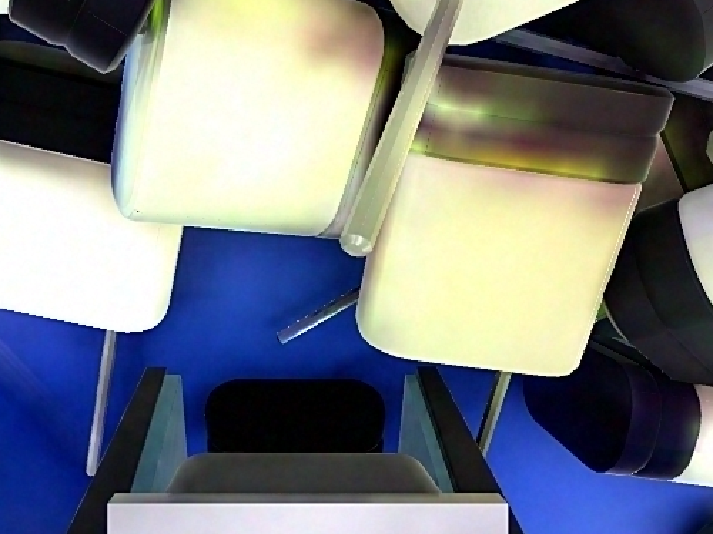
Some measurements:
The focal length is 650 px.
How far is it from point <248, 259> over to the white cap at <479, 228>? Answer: approx 5.6 centimeters
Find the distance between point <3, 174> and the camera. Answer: That's 10.5 centimeters.
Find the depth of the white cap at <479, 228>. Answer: Estimated at 10.0 centimeters.
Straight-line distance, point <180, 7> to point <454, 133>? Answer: 4.1 centimeters or so.
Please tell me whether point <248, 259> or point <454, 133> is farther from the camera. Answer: Point <248, 259> lies farther out.
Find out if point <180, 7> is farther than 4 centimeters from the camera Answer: Yes
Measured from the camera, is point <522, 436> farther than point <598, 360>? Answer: Yes
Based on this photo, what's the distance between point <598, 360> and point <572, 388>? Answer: It comes to 1.0 centimeters.
